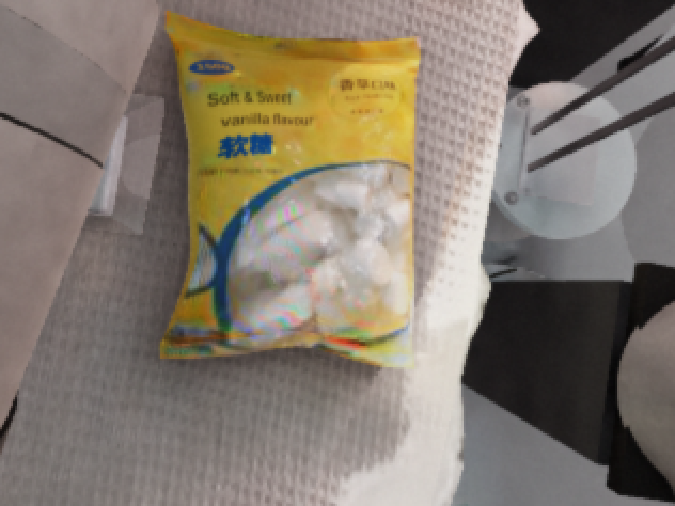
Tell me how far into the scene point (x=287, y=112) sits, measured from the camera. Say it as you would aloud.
Thirty-eight centimetres.
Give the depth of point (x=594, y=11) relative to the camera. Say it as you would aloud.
Seventy-two centimetres.
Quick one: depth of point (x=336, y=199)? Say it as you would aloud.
Thirty-seven centimetres.
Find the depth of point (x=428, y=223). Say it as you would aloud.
Forty-three centimetres.
